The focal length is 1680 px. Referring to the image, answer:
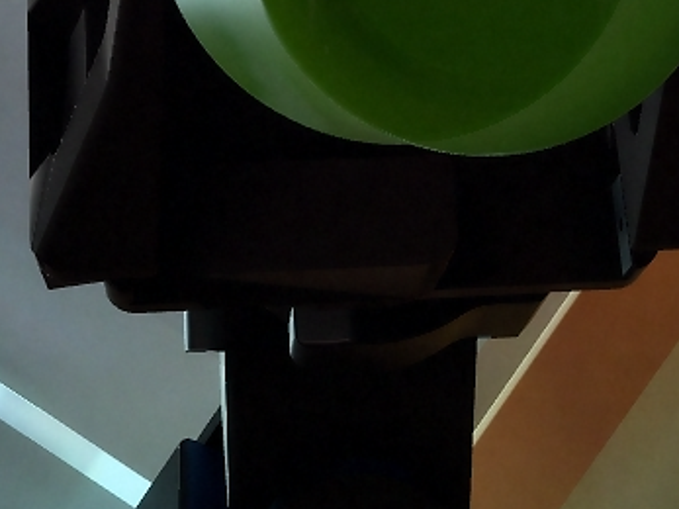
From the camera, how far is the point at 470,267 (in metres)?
0.312

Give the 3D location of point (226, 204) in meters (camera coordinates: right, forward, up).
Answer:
(-0.019, 0.290, 0.009)

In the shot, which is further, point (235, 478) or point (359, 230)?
point (235, 478)

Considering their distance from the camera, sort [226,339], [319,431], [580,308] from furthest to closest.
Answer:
[580,308] > [319,431] > [226,339]

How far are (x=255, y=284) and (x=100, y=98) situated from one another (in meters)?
0.064

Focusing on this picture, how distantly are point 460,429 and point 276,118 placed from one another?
108mm

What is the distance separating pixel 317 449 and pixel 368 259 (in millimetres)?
112

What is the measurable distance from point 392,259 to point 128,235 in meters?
0.046

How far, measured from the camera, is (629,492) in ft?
2.877

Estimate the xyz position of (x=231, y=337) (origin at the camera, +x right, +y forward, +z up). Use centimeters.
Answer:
(-2.3, 35.7, -1.7)

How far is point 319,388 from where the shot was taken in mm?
383

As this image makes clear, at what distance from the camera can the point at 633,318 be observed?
3.247 ft

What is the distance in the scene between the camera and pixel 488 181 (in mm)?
317

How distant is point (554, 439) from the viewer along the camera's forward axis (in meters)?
1.002

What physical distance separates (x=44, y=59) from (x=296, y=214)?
1.99 inches

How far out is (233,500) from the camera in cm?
39.5

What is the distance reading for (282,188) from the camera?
0.955 ft

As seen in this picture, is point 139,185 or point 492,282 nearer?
point 139,185

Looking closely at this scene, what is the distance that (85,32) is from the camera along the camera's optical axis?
0.281 m

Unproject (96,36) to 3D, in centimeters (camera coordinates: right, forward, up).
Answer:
(-4.0, 28.1, 3.6)

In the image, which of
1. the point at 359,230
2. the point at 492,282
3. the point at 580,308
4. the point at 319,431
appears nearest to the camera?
the point at 359,230

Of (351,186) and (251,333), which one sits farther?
(251,333)

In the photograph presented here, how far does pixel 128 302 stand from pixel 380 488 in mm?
106
